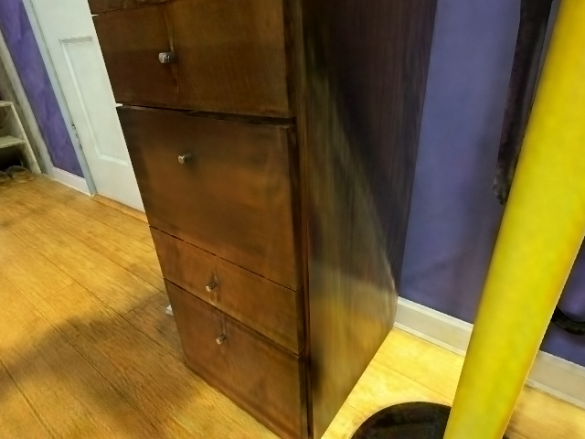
Q: For this image, determine the depth of the spot at pixel (134, 270). Report lengths in cm. Answer in JSON.
A: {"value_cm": 120.4}
Q: Distance of the drawer near (228, 353) from the lens (cm)? Answer in JSON.
A: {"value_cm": 67.1}
Q: Please report the distance between the lens and the spot at pixel (142, 80). Report lengths in cm. Answer in JSON.
A: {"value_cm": 48.2}
Q: Is the spot at pixel (236, 154) located more distant from the camera compared to the spot at pixel (446, 213)? Answer in JSON.
A: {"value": false}
Q: Is the spot at pixel (80, 30) more distant from the camera than 300 cm? Answer in JSON.
A: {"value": false}
Q: which is nearer, the spot at pixel (87, 29) or the spot at pixel (201, 98)
Answer in JSON.
A: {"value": "spot at pixel (201, 98)"}
Q: how far is it the drawer near (228, 353) to the spot at pixel (87, 29)
Report lengths in cm. Answer in JSON.
A: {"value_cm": 128.4}
Q: Compute the norm of the vector from the spot at pixel (201, 98) to the spot at pixel (142, 80). Report lengths in cm. Answer in JSON.
A: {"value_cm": 12.5}
